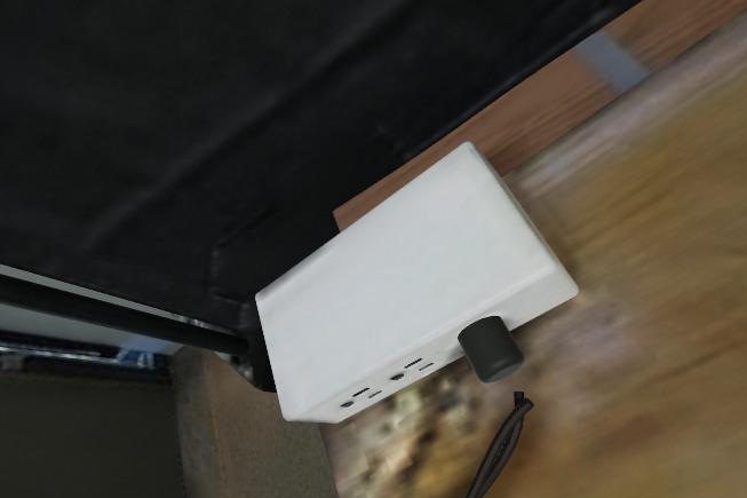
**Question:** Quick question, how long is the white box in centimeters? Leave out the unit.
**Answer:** 13.8

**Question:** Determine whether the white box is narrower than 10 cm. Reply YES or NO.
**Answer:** YES

